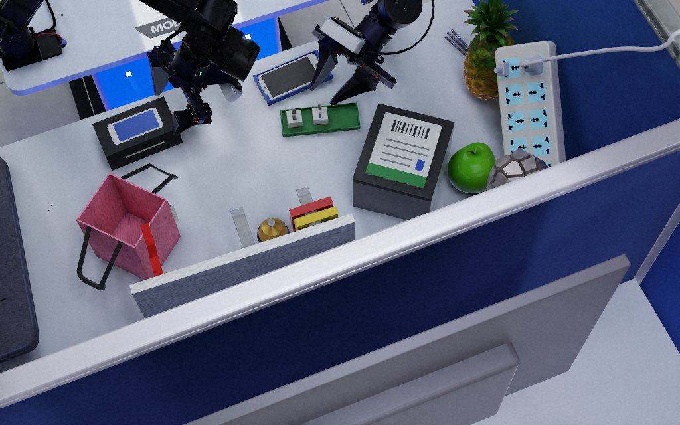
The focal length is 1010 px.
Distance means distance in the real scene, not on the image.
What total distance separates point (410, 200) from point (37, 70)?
73.7 cm

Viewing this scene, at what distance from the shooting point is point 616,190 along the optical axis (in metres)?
1.252

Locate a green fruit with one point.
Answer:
(470,165)

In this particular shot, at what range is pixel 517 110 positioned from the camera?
1.617 meters

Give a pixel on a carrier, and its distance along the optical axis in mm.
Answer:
(119, 215), 1662 mm

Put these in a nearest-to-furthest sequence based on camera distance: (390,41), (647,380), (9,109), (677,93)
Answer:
1. (677,93)
2. (647,380)
3. (390,41)
4. (9,109)

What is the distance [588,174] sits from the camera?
3.866ft

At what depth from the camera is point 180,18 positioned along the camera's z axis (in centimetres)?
151.7

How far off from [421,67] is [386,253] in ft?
2.446

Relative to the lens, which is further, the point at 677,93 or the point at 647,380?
the point at 647,380

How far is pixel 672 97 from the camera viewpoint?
4.303ft

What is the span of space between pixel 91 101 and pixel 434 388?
65.37 inches

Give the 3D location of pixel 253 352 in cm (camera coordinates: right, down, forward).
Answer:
(-10.7, 17.2, 123.9)

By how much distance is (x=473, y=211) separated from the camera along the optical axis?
45.61 inches

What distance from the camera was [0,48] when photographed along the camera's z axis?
5.892 feet

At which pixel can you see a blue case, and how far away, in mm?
(302, 89), 1784 mm

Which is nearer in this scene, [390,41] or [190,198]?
[190,198]

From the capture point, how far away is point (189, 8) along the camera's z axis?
149.1cm

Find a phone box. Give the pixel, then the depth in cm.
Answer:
[123, 149], 168.8 cm

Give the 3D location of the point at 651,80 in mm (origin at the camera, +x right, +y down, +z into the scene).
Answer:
(417, -177, 1349)

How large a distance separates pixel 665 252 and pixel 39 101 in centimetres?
177.2

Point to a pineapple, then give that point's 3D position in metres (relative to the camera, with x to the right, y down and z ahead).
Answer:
(480,69), at (0.236, -0.240, 1.691)
